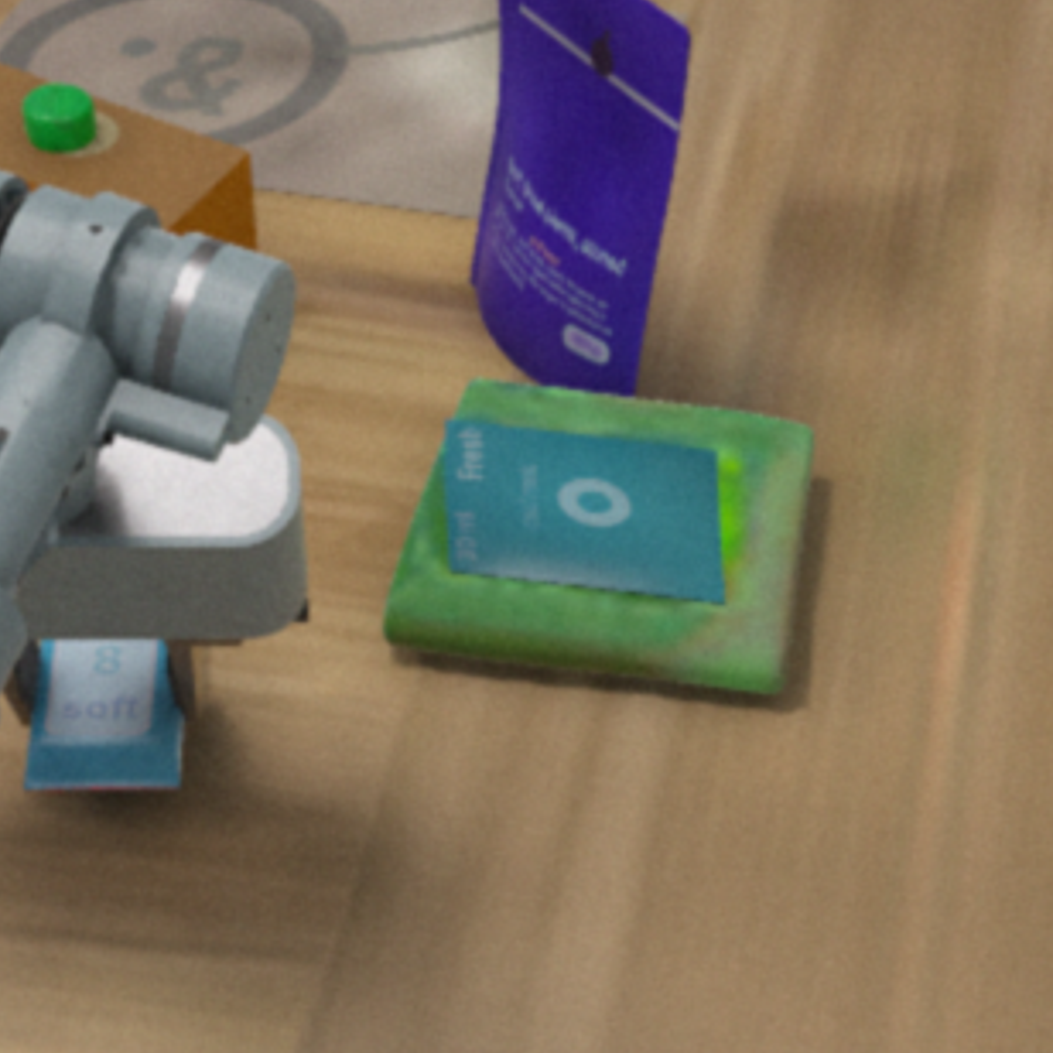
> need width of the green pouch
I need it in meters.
0.113 metres
